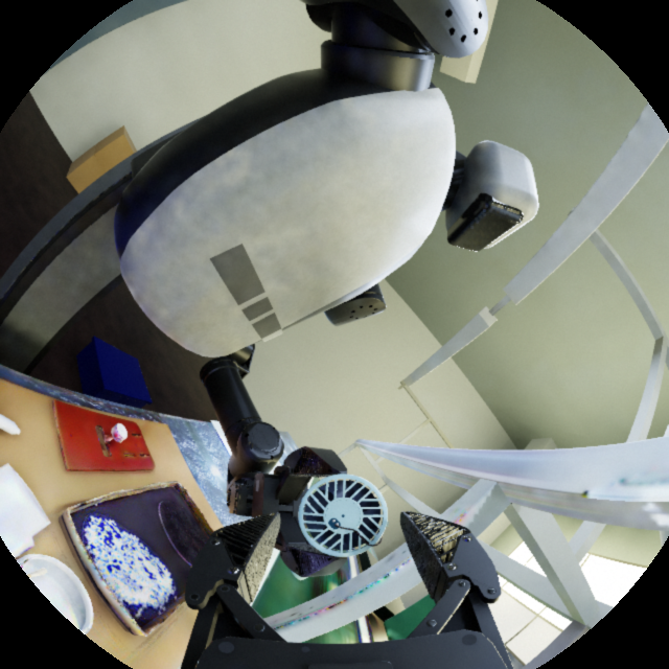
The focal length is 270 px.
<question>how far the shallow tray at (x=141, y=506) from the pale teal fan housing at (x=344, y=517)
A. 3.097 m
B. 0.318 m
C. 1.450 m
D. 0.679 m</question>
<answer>B. 0.318 m</answer>
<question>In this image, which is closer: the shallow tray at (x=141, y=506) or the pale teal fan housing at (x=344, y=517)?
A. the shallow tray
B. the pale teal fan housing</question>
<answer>B. the pale teal fan housing</answer>
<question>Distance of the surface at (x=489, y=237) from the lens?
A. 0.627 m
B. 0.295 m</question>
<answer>B. 0.295 m</answer>
